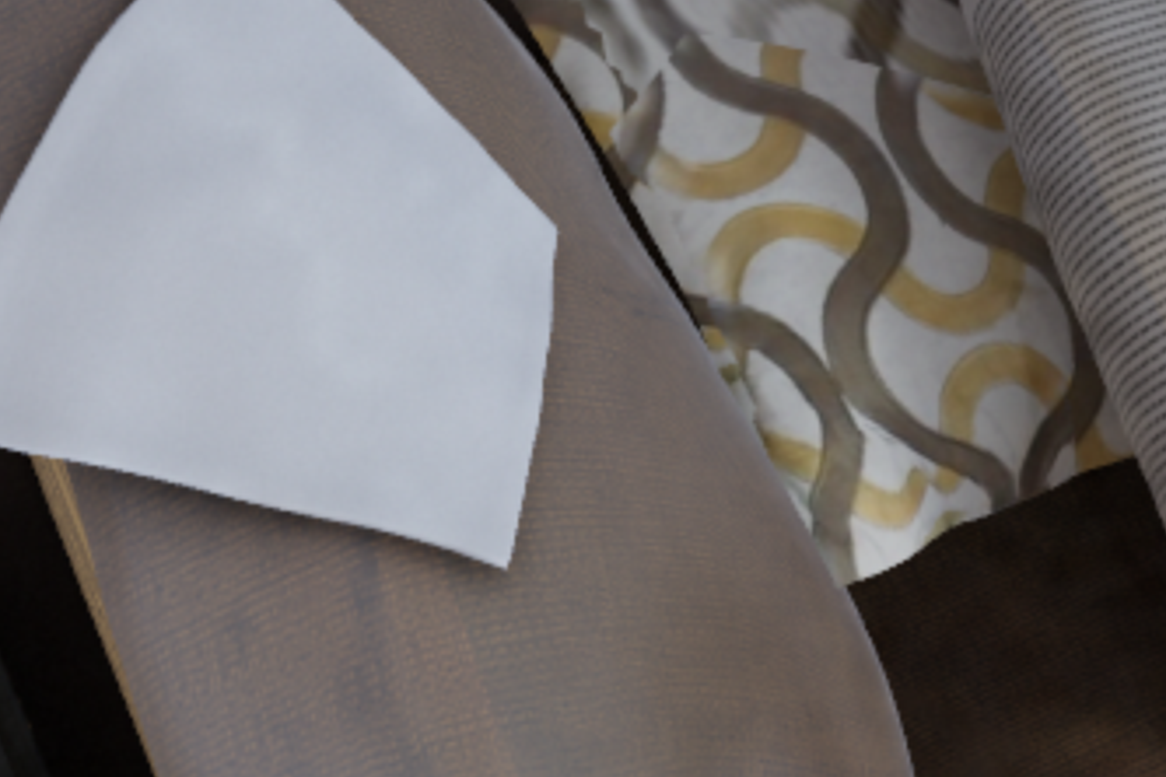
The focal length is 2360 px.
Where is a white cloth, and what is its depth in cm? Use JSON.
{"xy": [288, 211], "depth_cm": 89.8}
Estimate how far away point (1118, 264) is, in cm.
106.4
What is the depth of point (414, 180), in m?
0.95
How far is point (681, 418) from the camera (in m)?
1.01
